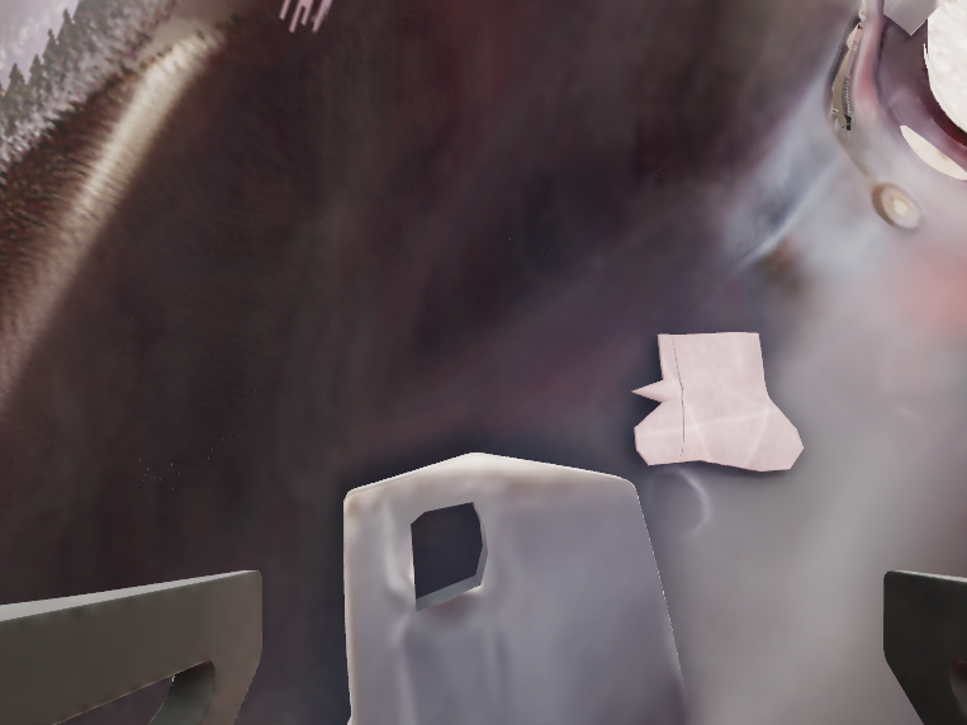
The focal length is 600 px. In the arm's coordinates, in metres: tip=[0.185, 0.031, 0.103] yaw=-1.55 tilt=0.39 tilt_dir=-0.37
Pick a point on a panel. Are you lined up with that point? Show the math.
Panel: pixel (448, 682)
Where the gripper would land: (500, 559)
Error right in the picture ~ -0.015 m
Error up in the picture ~ -0.033 m
Picture right, in the arm's axes = (cos(yaw), sin(yaw)) = (cos(-1.55), sin(-1.55)) = (0.021, -1.000)
Picture up, in the arm's axes = (-sin(yaw), cos(yaw)) = (1.000, 0.021)
Move = error right * picture right + error up * picture up = -0.015 * (0.021, -1.000) + (-0.033) * (1.000, 0.021) = (-0.033, 0.014) m
New position = tip + move = (0.185, 0.031) + (-0.033, 0.014) = (0.152, 0.045) m
Length of the move = sqrt((-0.033)**2 + 0.014**2) = 0.036 m
Lined up (within 0.02 m)? 0.036 >= 0.02, so no
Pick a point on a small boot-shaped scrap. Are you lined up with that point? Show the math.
Small boot-shaped scrap: pixel (726, 369)
Where the gripper would land: (500, 559)
Error right in the picture ~ 0.089 m
Error up in the picture ~ 0.065 m
Picture right, in the arm's axes = (cos(yaw), sin(yaw)) = (cos(-1.55), sin(-1.55)) = (0.021, -1.000)
Picture up, in the arm's axes = (-sin(yaw), cos(yaw)) = (1.000, 0.021)
Move = error right * picture right + error up * picture up = 0.089 * (0.021, -1.000) + 0.065 * (1.000, 0.021) = (0.067, -0.088) m
New position = tip + move = (0.185, 0.031) + (0.067, -0.088) = (0.252, -0.057) m
Length of the move = sqrt(0.067**2 + (-0.088)**2) = 0.111 m
Lined up (within 0.02 m)? 0.111 >= 0.02, so no
